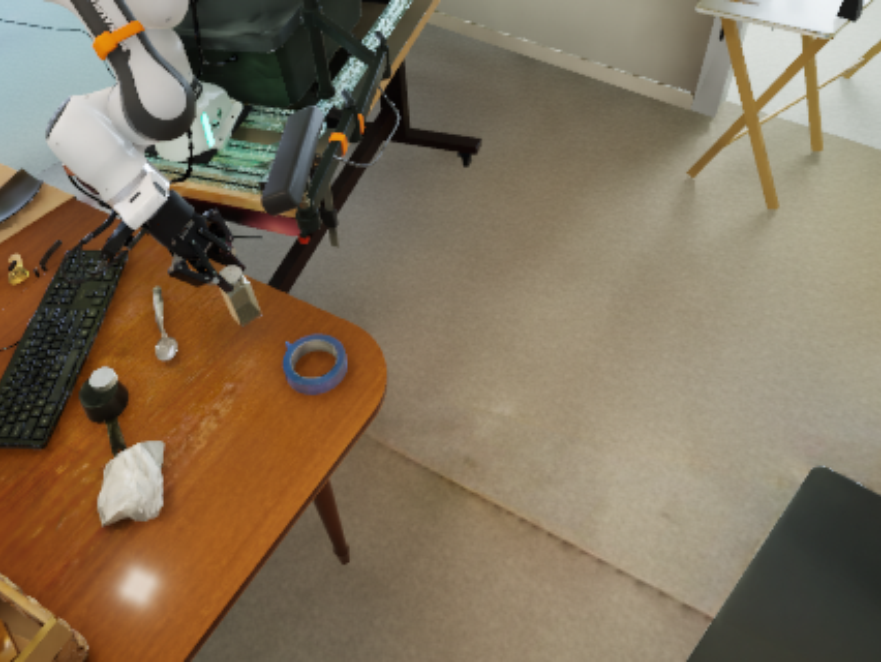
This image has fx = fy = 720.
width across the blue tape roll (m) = 0.105
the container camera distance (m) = 1.197
